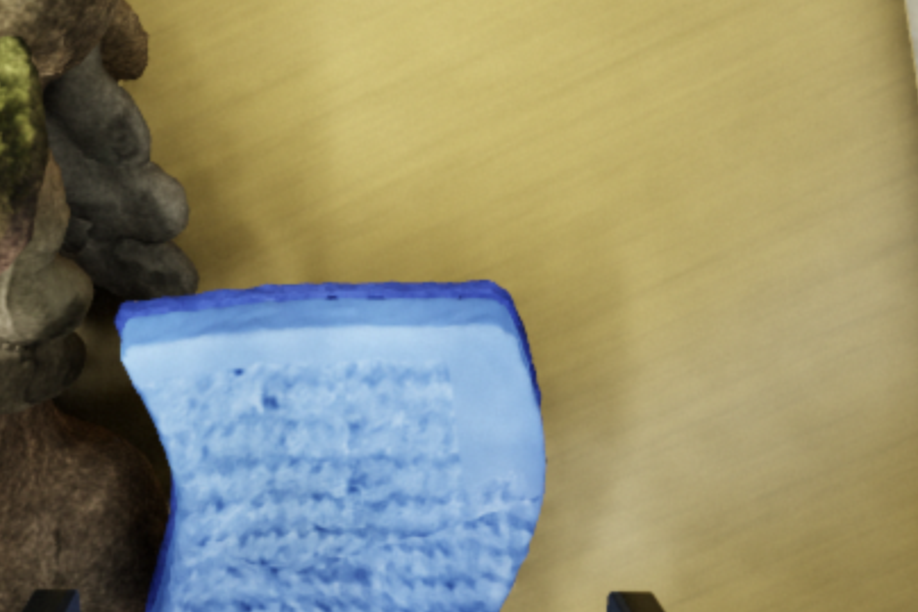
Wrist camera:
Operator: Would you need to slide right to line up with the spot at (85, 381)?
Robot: no
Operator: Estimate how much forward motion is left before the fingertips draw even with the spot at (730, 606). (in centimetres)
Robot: Estimated 5.0 centimetres.
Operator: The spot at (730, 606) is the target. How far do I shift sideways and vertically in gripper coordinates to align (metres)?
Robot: Move 0.091 metres to the right and 0.028 metres down.
